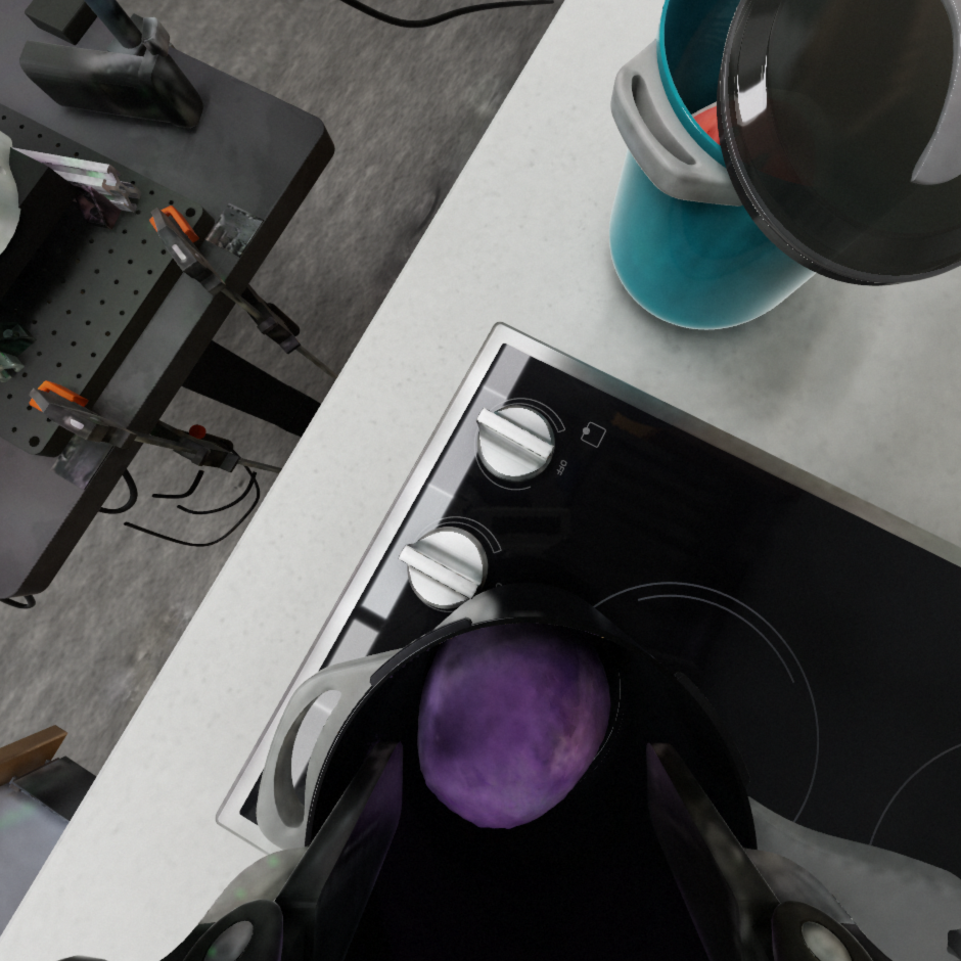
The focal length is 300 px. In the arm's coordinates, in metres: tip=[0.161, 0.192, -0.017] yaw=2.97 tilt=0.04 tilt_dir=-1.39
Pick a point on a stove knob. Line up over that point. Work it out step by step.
Stove knob: pixel (520, 443)
Going straight down, the gripper lands at: (523, 664)
Gap right in the picture ≈ -0.001 m
Gap up in the picture ≈ 0.110 m
Picture right, in the arm's axes = (cos(yaw), sin(yaw)) = (cos(2.97), sin(2.97)) = (-0.985, 0.171)
Picture up, in the arm's axes = (-sin(yaw), cos(yaw)) = (-0.171, -0.985)
Move = gap right · picture right + gap up · picture up = -0.001 · (-0.985, 0.171) + 0.110 · (-0.171, -0.985) = (-0.018, -0.109) m
Target = tip + move = (0.161, 0.192) + (-0.018, -0.109) = (0.143, 0.083) m
Distance to move = √((-0.018)² + (-0.109)²) = 0.110 m
Lined up before the move (within 0.02 m)? 0.110 ≥ 0.02, so no
